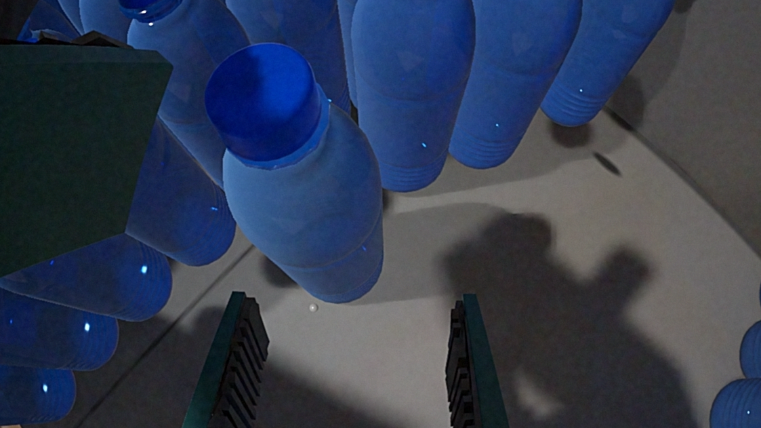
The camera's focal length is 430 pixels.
distance from fingertips to the blue bottle cap at (x=261, y=92): 7.3 centimeters
the spot at (x=263, y=140) lateral offset from jaws: left 1.8 centimeters
lateral move to align with the spot at (x=248, y=110): left 2.2 centimeters
fingertip plane to the spot at (x=263, y=140): 0.5 centimeters
